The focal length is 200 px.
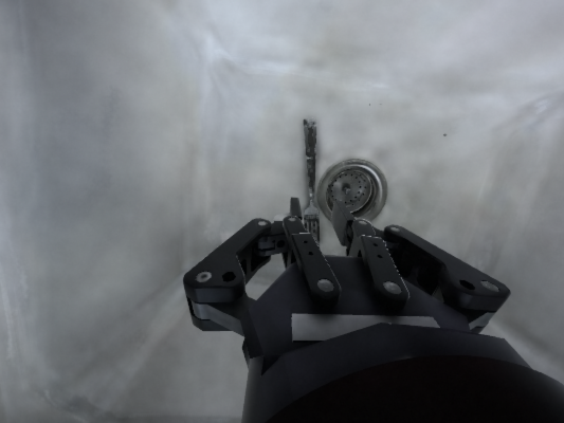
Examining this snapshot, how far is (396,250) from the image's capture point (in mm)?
126

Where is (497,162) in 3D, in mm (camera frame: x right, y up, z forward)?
(336, 77, 291)

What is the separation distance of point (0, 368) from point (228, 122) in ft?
0.998

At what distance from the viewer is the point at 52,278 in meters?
0.148

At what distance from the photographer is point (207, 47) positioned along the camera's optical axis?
252mm

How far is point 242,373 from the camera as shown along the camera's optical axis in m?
0.208

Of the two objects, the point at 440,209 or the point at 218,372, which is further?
the point at 440,209

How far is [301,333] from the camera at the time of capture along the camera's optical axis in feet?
0.199

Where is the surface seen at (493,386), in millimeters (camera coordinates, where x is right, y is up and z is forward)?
(30, -25, 27)

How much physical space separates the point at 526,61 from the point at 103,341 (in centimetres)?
53.7

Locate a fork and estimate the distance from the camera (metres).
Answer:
[309, 136], 0.292 metres

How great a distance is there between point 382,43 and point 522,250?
1.143 ft

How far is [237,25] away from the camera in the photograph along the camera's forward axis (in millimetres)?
229

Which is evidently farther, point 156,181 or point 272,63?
point 272,63

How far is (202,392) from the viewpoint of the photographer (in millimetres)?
189

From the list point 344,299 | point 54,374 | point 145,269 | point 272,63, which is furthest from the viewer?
point 272,63

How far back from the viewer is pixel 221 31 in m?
0.238

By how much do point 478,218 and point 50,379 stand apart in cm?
53.6
